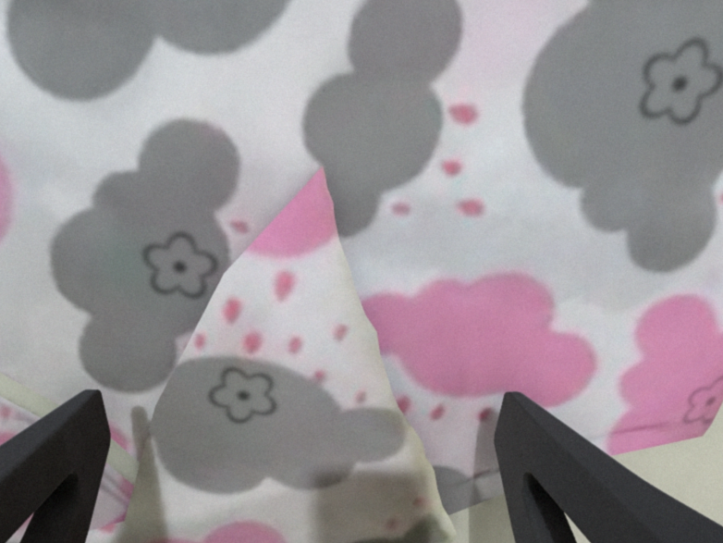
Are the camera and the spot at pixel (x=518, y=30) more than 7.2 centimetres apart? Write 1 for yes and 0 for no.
1
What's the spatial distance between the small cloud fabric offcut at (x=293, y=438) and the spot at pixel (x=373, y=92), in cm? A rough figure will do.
8 centimetres.
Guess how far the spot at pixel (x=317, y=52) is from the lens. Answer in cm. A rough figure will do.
9 centimetres.
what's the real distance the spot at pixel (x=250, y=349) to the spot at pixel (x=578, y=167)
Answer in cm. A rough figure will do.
8 centimetres.
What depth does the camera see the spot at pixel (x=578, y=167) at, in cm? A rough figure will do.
11 centimetres.
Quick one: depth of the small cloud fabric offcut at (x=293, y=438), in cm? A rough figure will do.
13 centimetres.
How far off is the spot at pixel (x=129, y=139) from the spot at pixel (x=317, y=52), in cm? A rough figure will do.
4 centimetres.
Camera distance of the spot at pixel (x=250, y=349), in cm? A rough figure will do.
12 centimetres.
